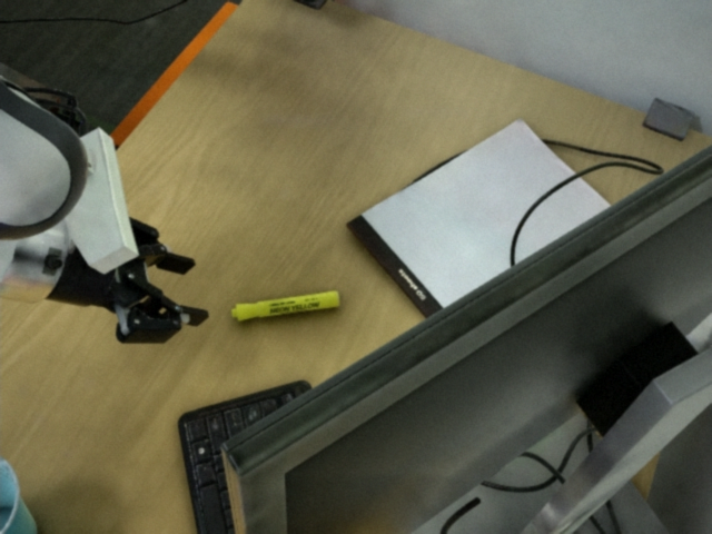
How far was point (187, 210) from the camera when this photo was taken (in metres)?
0.99

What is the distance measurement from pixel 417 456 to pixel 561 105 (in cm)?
83.0

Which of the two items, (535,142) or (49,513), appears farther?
(535,142)

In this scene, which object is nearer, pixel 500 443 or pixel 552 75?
pixel 500 443

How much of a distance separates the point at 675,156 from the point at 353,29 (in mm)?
485

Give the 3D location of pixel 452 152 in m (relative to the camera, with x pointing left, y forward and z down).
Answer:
(-0.126, 1.069, -0.150)

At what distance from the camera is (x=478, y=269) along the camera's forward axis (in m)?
0.96

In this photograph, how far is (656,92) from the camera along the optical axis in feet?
3.72

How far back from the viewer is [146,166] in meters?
1.03

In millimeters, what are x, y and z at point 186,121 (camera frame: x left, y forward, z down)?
(223, 1072, -191)

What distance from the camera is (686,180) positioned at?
386 mm

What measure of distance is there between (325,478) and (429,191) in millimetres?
683

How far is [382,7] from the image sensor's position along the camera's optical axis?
1.23 meters

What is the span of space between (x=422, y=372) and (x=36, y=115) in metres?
0.35

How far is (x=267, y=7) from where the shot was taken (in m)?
1.20

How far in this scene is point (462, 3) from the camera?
3.807ft
